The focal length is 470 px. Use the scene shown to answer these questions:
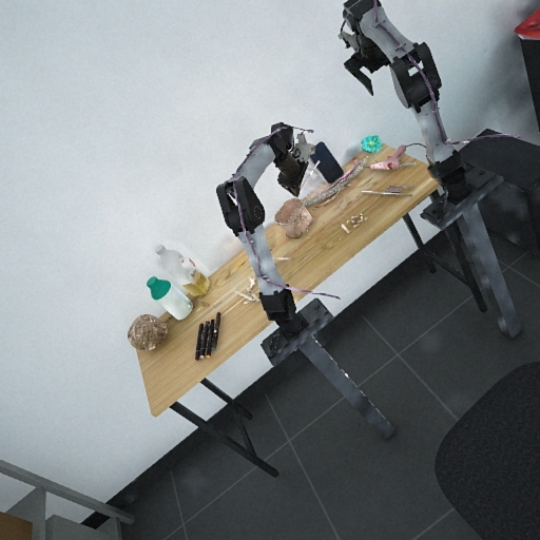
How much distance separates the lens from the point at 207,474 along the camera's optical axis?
85.07 inches

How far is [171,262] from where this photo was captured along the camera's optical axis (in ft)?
5.358

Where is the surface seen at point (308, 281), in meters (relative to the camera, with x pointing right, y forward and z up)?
(0.122, 1.493, -0.035)

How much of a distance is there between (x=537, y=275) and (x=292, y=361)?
1109 mm

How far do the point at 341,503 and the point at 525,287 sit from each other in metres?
1.120

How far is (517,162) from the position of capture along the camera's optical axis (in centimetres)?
176.1

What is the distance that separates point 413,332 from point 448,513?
0.726m

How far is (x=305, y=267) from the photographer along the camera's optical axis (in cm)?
154.2

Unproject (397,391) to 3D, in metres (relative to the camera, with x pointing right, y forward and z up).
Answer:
(0.518, 1.917, -0.496)

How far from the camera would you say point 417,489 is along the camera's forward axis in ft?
5.400

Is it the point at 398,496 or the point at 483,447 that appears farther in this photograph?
the point at 398,496

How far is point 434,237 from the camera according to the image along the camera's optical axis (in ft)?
7.183

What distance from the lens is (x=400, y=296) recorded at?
2.208 metres

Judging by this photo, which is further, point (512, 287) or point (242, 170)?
point (512, 287)

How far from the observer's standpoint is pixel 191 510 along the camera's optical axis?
2082 millimetres

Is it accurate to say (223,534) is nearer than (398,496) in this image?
No

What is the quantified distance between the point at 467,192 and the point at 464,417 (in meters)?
0.618

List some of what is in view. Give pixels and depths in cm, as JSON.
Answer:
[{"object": "clear bottle", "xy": [184, 272], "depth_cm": 166.9}, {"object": "twine ball", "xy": [151, 336], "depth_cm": 164.6}, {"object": "silver glitter tinsel strands", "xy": [357, 170], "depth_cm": 170.8}, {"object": "basket", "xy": [289, 214], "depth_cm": 169.8}]
